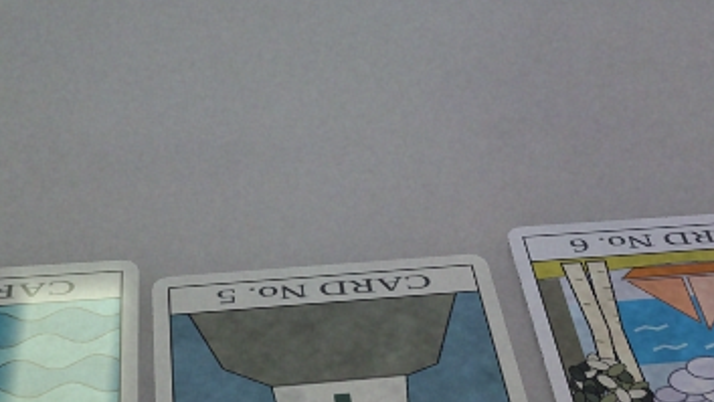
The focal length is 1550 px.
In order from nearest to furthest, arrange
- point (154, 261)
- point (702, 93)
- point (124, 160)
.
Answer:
point (154, 261) → point (124, 160) → point (702, 93)

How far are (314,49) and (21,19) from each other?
64mm

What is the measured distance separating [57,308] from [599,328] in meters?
0.092

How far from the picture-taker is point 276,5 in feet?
1.138

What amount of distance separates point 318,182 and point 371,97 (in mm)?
31

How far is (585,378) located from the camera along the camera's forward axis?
0.250m

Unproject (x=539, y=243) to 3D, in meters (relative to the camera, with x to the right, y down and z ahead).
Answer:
(0.033, 0.008, 0.278)

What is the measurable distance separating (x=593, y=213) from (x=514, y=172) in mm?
19

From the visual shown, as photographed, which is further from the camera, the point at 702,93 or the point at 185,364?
the point at 702,93

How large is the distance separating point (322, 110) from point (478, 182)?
1.52 inches

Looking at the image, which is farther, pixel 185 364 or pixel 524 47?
pixel 524 47

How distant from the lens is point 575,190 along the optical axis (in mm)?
293

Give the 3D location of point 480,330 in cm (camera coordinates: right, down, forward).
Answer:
(2.1, 2.2, 25.9)

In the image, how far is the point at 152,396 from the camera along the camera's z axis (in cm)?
24.9

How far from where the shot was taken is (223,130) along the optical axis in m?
0.308

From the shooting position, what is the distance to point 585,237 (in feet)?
0.917

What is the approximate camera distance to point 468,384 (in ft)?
0.817

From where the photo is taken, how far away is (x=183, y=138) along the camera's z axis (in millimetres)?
306

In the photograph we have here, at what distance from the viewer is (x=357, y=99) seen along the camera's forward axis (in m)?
0.317

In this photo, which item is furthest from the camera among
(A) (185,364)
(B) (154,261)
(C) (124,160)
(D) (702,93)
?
(D) (702,93)

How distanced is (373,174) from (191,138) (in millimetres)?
37

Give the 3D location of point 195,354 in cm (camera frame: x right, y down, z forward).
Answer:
(-2.6, 2.5, 25.5)

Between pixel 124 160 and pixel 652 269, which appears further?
pixel 124 160
